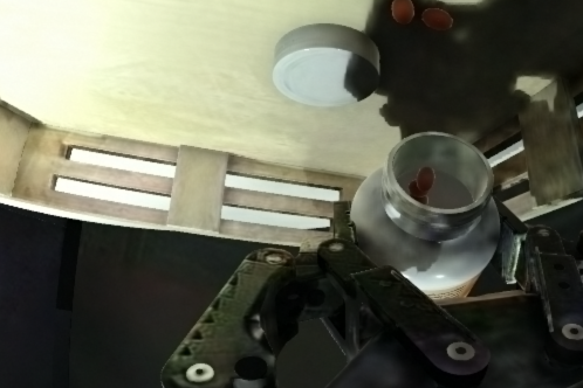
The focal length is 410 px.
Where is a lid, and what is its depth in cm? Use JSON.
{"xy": [301, 55], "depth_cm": 13.3}
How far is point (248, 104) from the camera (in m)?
0.186
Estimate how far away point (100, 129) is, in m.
0.214
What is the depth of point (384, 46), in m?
0.143
